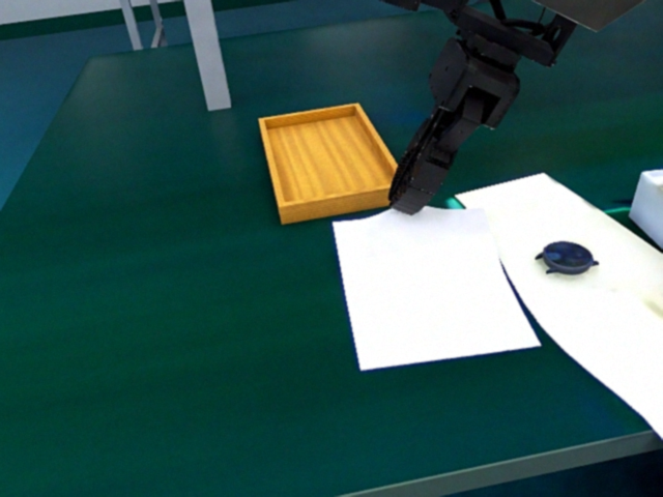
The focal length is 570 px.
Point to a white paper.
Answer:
(409,265)

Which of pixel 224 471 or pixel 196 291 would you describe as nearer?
pixel 224 471

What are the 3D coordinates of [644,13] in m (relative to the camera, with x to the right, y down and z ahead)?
(0.679, -0.509, 1.232)

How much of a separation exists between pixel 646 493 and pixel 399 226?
95.8cm

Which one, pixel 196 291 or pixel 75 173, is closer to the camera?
pixel 196 291

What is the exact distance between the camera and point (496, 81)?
47.2 cm

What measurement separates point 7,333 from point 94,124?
0.524 meters

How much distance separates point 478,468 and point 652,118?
654mm

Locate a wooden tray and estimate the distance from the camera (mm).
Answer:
(336, 200), 678 mm

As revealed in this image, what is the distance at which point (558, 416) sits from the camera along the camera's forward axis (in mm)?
435

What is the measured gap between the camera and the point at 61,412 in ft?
1.572

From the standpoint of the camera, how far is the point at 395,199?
0.569 meters

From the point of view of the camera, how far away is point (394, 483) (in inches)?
15.85

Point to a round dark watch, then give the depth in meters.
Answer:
(575, 253), 0.568 meters

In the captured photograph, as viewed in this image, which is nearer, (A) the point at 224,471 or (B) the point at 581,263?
(A) the point at 224,471

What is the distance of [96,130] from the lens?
0.963 m

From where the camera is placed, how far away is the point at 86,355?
53.1cm

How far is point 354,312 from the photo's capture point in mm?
544

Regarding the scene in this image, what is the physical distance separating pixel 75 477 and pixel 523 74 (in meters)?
0.926

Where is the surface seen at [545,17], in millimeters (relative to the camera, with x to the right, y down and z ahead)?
(480, -519, 1275)
